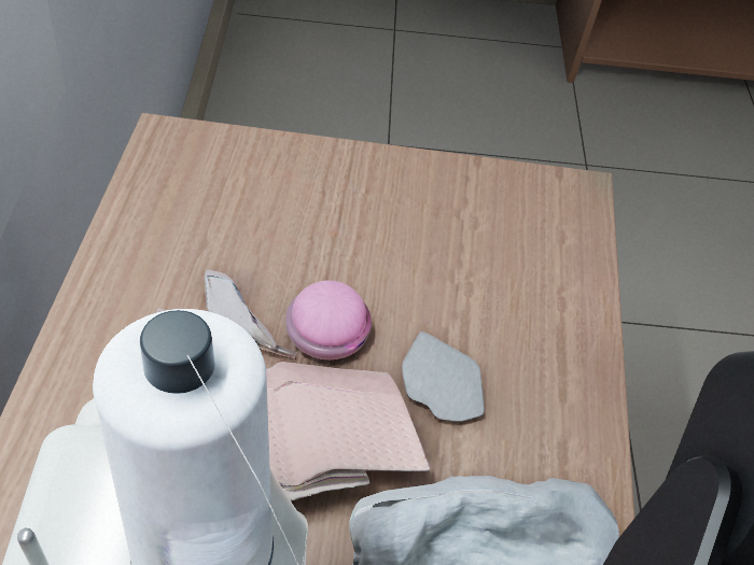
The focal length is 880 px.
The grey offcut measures 0.071 m across.
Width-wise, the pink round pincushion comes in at 0.063 m.
